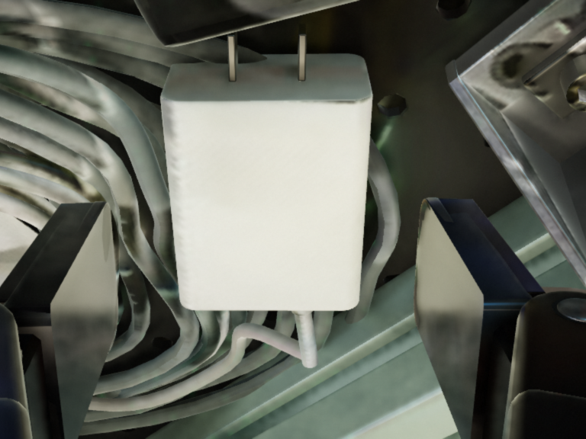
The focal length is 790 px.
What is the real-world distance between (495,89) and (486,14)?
0.014 m

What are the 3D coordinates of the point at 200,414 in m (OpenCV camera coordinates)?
(-0.029, 0.061, 0.243)

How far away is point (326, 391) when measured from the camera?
0.218 meters

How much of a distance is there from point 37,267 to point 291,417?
0.406 ft

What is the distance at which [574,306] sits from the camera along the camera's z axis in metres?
0.080

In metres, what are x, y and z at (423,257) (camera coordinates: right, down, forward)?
(0.020, 0.006, 0.121)

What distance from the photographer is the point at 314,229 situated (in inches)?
5.99

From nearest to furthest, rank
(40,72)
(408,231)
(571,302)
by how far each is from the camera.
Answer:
(571,302) < (40,72) < (408,231)

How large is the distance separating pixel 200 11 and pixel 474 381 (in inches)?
2.13

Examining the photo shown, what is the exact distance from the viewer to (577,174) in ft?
0.533

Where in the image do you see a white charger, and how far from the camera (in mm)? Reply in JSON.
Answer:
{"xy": [269, 205], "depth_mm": 149}

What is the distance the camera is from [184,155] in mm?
143

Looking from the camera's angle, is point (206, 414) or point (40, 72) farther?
point (206, 414)

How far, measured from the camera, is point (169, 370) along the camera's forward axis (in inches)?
8.45

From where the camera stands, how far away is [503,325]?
0.290 feet

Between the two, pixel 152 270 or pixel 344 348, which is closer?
pixel 152 270

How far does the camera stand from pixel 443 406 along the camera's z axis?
0.570 ft

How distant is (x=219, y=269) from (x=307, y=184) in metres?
0.026
